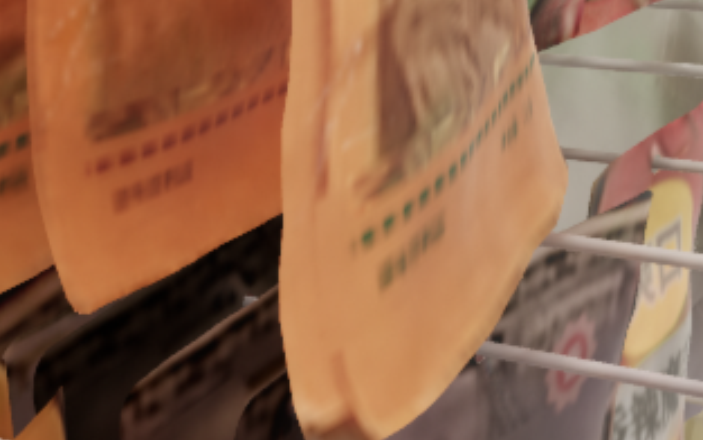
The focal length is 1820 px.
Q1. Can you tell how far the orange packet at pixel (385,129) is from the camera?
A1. 34.9cm

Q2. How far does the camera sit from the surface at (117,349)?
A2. 50.1cm

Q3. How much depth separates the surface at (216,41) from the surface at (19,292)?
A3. 13.2cm

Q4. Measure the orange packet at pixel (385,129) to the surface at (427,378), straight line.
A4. 5.2cm

